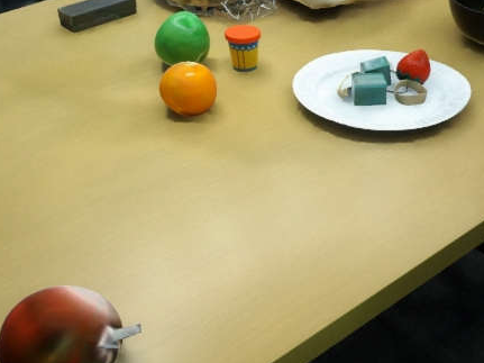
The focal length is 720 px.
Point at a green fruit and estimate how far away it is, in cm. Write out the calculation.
Position in the image: (179, 30)
Endpoints: (153, 40), (209, 36)
Apparent span = sqrt((209 - 153)^2 + (40 - 36)^2) = 56 px
Actual span: about 8.1 cm
Depth = focal length * actual span / apparent span = 720 * 8.1 / 56 = 104.1 cm
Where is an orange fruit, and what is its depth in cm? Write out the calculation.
Position in the image: (191, 84)
Endpoints: (159, 89), (216, 89)
Apparent span = 216 - 159 = 57 px
Actual span: about 7.3 cm
Depth = focal length * actual span / apparent span = 720 * 7.3 / 57 = 92.2 cm
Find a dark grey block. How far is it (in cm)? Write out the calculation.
Position in the image: (92, 11)
Endpoints: (60, 22), (135, 0)
Apparent span = sqrt((135 - 60)^2 + (22 - 0)^2) = 78 px
Actual span: about 13.4 cm
Depth = focal length * actual span / apparent span = 720 * 13.4 / 78 = 123.7 cm
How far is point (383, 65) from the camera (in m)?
0.949
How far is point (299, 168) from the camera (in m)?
0.827
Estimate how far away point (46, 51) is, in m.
1.153
